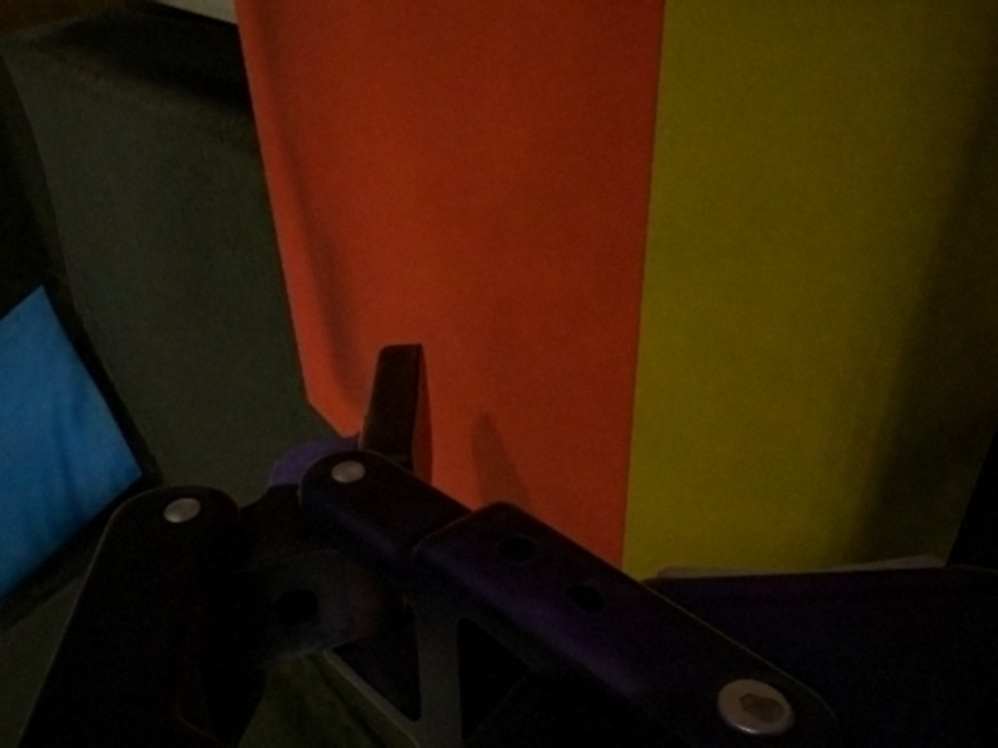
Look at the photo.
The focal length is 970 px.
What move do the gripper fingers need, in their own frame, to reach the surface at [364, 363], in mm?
60 millimeters to the left, 21 millimeters down, 38 millimeters forward.
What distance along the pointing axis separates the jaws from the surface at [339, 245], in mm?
Approximately 36 millimeters.
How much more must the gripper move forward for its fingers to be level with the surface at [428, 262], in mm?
Approximately 6 millimeters.
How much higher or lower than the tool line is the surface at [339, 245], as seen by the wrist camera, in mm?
8 millimeters up.
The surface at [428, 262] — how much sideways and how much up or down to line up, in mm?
43 millimeters to the left, 14 millimeters up.
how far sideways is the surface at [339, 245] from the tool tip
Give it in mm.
63 millimeters to the left.
